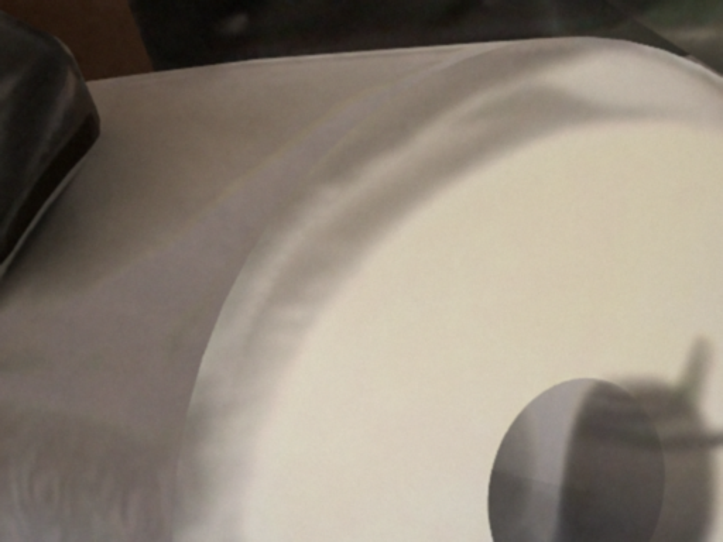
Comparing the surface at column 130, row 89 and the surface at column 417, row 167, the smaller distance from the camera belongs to the surface at column 417, row 167.
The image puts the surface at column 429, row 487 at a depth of 47.2 cm.
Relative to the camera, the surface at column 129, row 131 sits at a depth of 53.9 cm.
